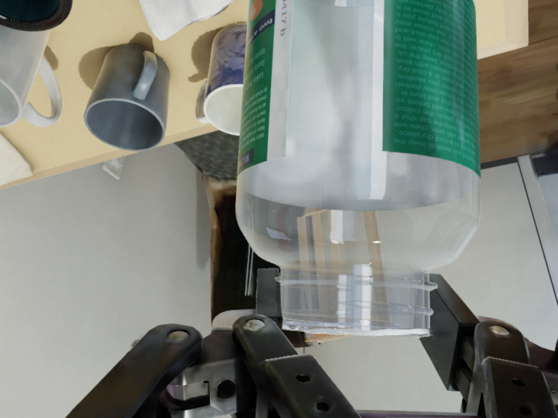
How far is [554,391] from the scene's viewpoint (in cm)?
12.4

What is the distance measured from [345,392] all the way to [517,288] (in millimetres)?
703

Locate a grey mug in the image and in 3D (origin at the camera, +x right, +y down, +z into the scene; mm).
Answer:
[141,95], at (-144, -119, 525)

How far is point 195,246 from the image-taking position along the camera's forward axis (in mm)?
1570

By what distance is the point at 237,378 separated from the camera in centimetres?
12.2

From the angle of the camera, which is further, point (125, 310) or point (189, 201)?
point (189, 201)

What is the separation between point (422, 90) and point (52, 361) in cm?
103.5

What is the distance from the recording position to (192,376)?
0.384ft

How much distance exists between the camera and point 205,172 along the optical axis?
1.311m

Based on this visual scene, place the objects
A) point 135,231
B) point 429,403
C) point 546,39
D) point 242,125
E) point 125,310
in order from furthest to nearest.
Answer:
point 429,403
point 546,39
point 135,231
point 125,310
point 242,125

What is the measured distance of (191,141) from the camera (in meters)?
1.203

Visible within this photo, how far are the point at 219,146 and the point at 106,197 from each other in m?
0.303

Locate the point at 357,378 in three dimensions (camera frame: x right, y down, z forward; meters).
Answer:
(0.283, 0.609, 1.800)

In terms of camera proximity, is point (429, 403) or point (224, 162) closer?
point (224, 162)

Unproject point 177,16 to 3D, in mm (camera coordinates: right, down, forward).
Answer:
(-100, -190, 495)

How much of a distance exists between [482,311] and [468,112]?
5.787 ft

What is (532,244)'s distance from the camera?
1787 mm

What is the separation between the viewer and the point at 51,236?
3.432 feet
